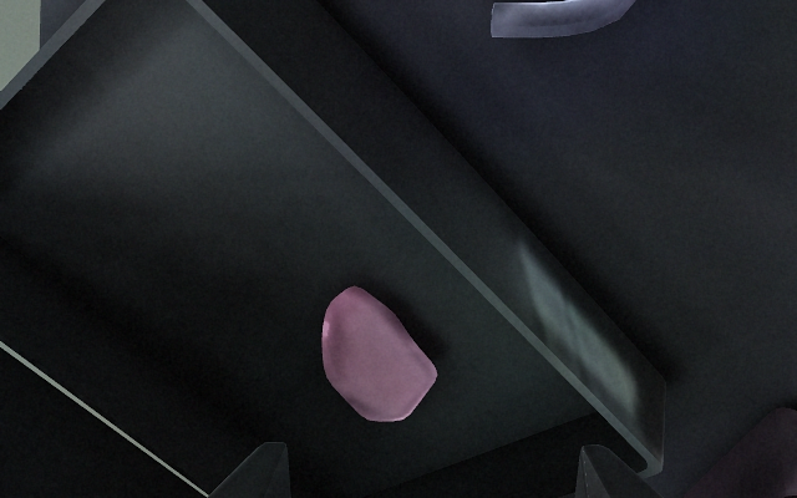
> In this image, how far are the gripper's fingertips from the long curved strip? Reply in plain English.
Straight-line range from the fingertips to the long curved strip: 6.3cm.
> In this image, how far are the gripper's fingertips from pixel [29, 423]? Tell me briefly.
Straight-line range from the fingertips to pixel [29, 423]: 11.7cm.
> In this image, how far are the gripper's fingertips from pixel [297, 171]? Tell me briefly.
Straight-line range from the fingertips to pixel [297, 171]: 8.1cm.
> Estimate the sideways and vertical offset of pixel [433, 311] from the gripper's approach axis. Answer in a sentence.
To line the gripper up with pixel [433, 311] in its own frame, it should move 0.2cm to the right and 2.3cm down.
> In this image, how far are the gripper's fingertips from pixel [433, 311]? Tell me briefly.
Straight-line range from the fingertips to pixel [433, 311]: 8.2cm.
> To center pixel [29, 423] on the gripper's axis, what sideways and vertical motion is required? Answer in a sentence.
The alignment correction needed for pixel [29, 423] in the end effector's frame is 8.4cm to the left and 4.5cm down.
